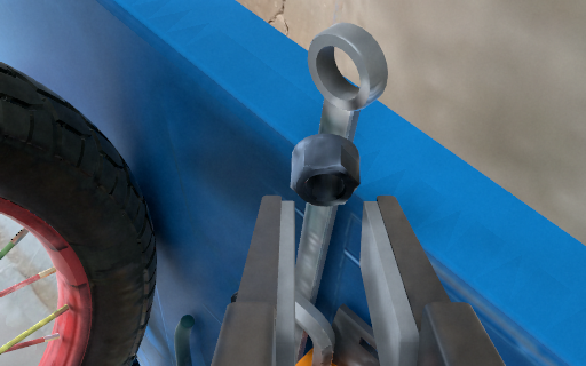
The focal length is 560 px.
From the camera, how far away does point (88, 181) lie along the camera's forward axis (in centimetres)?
28.1

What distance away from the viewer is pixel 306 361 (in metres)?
0.271

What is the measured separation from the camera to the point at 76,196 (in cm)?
28.0

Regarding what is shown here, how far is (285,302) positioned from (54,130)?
7.87 inches

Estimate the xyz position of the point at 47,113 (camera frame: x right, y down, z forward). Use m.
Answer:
(-0.109, -0.031, 0.251)

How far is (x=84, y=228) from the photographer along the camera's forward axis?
0.302m

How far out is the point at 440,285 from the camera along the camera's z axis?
0.096m

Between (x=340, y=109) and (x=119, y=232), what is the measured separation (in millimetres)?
202

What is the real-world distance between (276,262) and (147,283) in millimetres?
286

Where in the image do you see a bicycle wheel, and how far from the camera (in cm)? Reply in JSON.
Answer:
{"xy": [88, 232], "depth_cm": 30.6}

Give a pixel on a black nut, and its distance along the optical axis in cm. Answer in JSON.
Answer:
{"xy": [334, 165], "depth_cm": 11.5}

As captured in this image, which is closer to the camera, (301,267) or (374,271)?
(374,271)

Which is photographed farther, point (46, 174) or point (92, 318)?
point (92, 318)

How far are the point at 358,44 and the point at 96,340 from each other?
1.032 ft

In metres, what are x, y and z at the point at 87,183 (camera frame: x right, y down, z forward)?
(-0.103, 0.000, 0.281)

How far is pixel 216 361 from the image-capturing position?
2.77 inches

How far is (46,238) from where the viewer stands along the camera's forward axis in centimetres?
30.0

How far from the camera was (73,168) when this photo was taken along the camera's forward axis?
270 millimetres

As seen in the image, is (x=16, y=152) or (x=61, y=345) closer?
(x=16, y=152)

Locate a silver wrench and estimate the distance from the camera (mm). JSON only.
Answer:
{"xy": [371, 74], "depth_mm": 141}
